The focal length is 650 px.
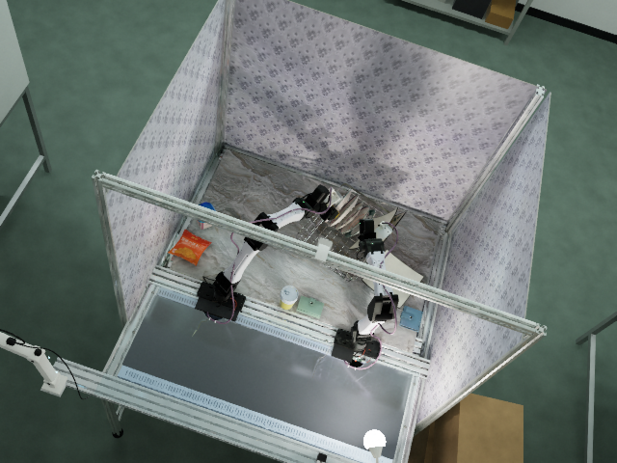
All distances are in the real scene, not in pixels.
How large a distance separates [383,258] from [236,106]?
1.038 m

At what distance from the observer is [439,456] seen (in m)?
2.800

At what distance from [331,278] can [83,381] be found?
1.108m

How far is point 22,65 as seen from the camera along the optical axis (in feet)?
10.111

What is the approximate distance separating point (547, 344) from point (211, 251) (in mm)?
2133

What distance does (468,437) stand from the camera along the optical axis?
2.636 m

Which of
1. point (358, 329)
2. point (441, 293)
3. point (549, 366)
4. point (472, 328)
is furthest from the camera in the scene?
point (549, 366)

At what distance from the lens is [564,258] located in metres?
4.136

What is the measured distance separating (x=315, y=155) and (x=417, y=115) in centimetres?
58.7

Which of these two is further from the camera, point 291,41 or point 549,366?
point 549,366

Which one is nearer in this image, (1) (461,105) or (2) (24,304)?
(1) (461,105)

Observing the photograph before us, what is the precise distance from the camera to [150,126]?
2.035 m

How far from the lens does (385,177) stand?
10.005ft

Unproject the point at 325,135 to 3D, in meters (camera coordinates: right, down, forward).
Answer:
(0.076, -0.433, 2.927)

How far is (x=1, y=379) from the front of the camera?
318.1 centimetres

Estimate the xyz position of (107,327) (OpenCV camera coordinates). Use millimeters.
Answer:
(-1056, 504, 3403)

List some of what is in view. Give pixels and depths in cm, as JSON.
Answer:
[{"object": "green rectangular case", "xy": [308, 308], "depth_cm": 277.6}, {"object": "blue rectangular case", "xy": [413, 320], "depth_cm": 283.1}]

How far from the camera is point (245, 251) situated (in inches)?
99.94
